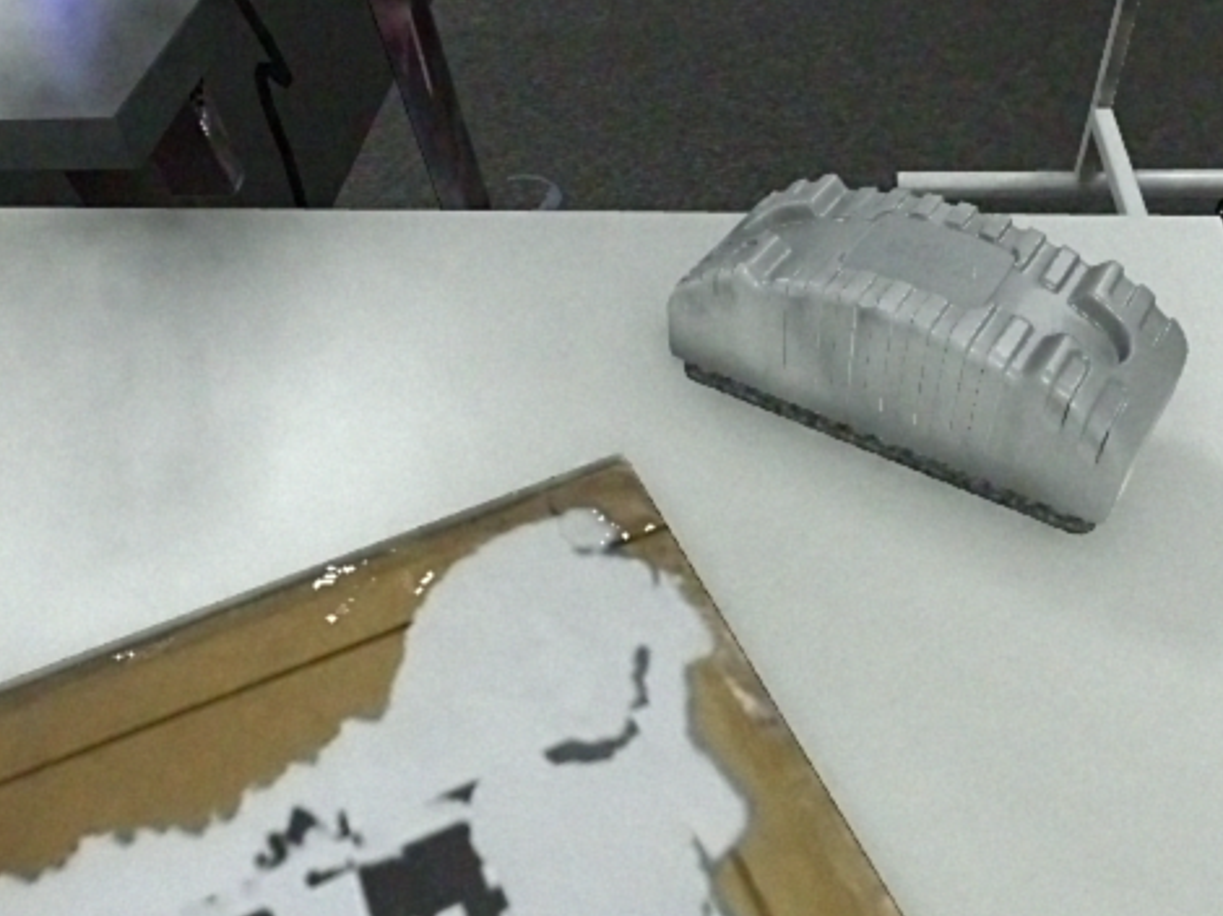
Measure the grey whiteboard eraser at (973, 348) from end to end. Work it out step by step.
Physical span ≈ 12.9 cm
Edge pixels: (716, 244), (1157, 423)
Apparent span = √((1157 - 716)² + (423 - 244)²) = 476 px
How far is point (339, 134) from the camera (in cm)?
182.3
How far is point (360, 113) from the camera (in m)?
1.866
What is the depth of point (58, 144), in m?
0.412
